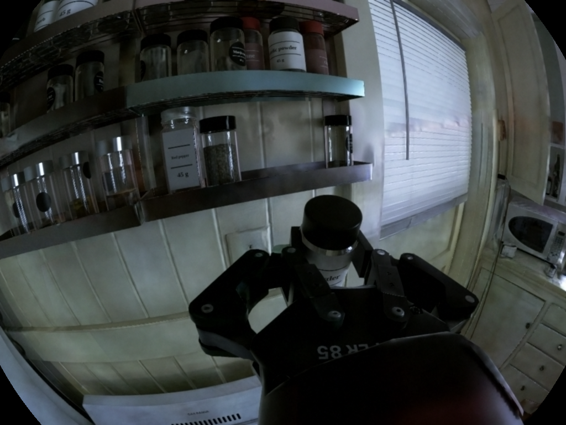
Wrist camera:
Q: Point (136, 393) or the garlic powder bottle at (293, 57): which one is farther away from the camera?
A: Point (136, 393) is further.
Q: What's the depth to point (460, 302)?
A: Estimated at 7.6cm.
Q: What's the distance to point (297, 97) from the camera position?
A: Estimated at 31.6cm.
